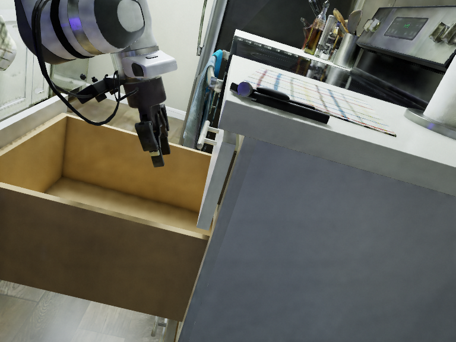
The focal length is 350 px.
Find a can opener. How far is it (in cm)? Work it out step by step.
Position in the image: (255, 95)
Opposite edges: (230, 85), (330, 115)
Span in pixels = √((330 − 230)² + (115 − 85)²) = 104 px
True span ≈ 13.8 cm
Distance from the camera = focal length × true span ÷ span in pixels = 350 × 13.8 ÷ 104 = 46.4 cm
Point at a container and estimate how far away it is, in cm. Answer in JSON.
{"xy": [332, 38], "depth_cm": 172.9}
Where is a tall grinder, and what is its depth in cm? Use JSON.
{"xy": [332, 24], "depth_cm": 173.7}
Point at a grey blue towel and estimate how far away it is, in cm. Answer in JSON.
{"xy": [193, 136], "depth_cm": 115.6}
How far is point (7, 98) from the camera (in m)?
1.962
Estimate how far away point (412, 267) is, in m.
0.560
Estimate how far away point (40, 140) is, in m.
0.785
